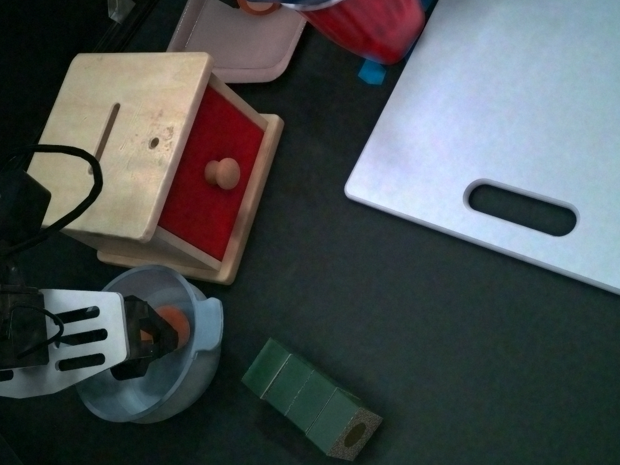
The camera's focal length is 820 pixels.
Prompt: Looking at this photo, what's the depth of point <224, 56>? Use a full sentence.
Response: The estimated depth of point <224, 56> from the camera is 0.754m.

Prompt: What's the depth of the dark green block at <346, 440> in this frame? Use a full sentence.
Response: From the lens, the dark green block at <346, 440> is about 0.527m away.

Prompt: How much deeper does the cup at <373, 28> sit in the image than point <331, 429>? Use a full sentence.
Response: With point <331, 429> set to zero depth, the cup at <373, 28> sits at 0.078m.

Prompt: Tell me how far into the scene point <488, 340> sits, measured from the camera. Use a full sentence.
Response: The distance from the camera to point <488, 340> comes out to 0.534m.

